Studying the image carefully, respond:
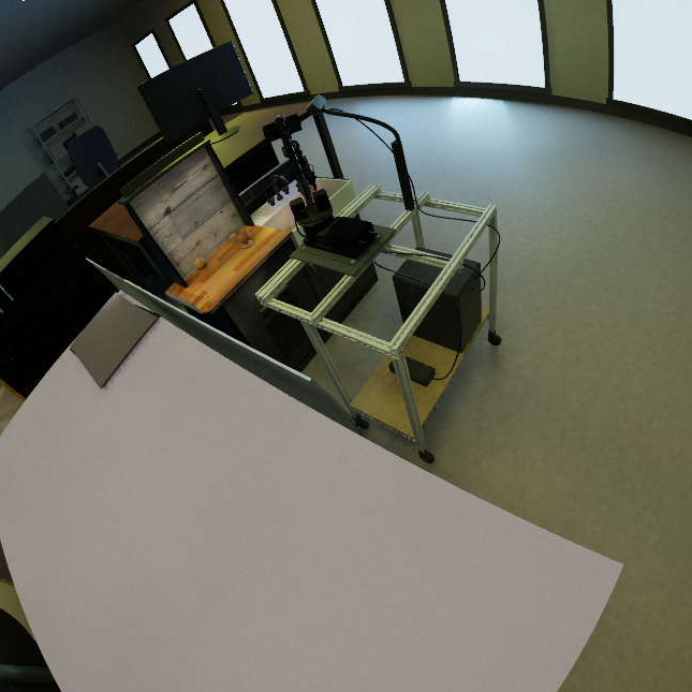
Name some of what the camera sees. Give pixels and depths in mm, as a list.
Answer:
- laptop (102, 334): 862 mm

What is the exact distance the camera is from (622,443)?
0.989 meters

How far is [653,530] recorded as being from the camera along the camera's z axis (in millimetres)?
788

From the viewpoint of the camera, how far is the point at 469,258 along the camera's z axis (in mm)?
1701

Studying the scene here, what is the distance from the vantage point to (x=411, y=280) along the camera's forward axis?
1075 mm

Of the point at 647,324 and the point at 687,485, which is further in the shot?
the point at 647,324

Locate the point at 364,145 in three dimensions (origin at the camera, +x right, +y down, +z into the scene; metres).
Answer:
(0.148, -1.671, 2.883)

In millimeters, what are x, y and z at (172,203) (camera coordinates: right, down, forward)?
(-559, -460, 1086)

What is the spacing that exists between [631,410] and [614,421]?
85 millimetres

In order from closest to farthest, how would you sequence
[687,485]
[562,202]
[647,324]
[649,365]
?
[687,485] → [649,365] → [647,324] → [562,202]

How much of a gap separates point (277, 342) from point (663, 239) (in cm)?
196.4

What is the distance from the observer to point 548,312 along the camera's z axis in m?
1.389

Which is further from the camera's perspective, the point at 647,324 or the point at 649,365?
the point at 647,324

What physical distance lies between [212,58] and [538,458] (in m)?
2.298

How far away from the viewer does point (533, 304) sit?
1436 millimetres

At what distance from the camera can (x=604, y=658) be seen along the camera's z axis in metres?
0.619

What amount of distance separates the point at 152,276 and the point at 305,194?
1.943 meters

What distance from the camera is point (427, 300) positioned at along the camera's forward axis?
77.9 cm
